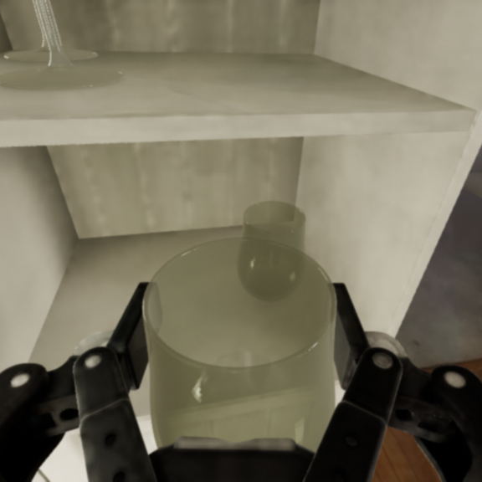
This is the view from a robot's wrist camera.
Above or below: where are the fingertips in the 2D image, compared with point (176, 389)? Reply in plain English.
In the 2D image, the fingertips are above point (176, 389).
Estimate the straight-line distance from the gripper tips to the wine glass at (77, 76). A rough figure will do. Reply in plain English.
Distance from the fingertips to the wine glass at (77, 76): 18 centimeters.
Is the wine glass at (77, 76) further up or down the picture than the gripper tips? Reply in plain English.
The wine glass at (77, 76) is further up in the picture.
